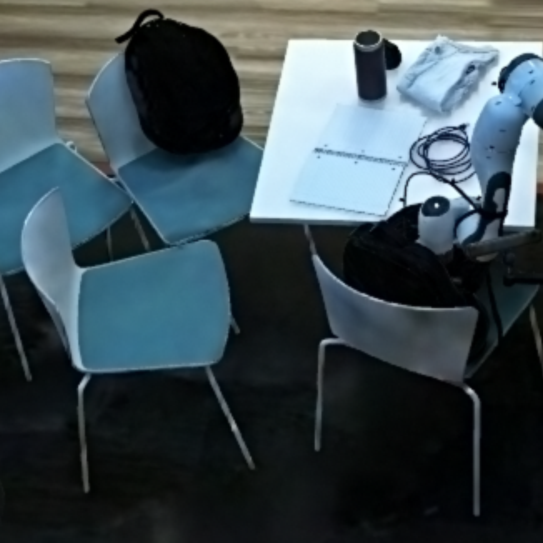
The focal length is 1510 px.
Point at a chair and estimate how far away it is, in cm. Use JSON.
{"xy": [9, 135], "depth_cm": 472.2}
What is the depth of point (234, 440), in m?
4.461
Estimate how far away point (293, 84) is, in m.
4.447
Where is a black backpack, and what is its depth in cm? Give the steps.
Location: (177, 69)
Opposite edges: (161, 13), (205, 152)
Apparent size = sqrt((205 - 161)^2 + (152 - 13)^2) = 146 px
Real size: about 44.2 cm
Depth = focal length * real size / apparent size = 1510 * 44.2 / 146 = 457.1 cm
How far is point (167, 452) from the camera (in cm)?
445.9
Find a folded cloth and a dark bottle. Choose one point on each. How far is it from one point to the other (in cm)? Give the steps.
Folded cloth: at (435, 82), depth: about 428.6 cm
Dark bottle: at (370, 62), depth: about 422.9 cm
Difference across the image: about 19.5 cm
Depth difference = 428.6 - 422.9 = 5.7 cm
Total distance = sqrt(difference across the image^2 + depth difference^2) = sqrt(19.5^2 + 5.7^2) = 20.3 cm
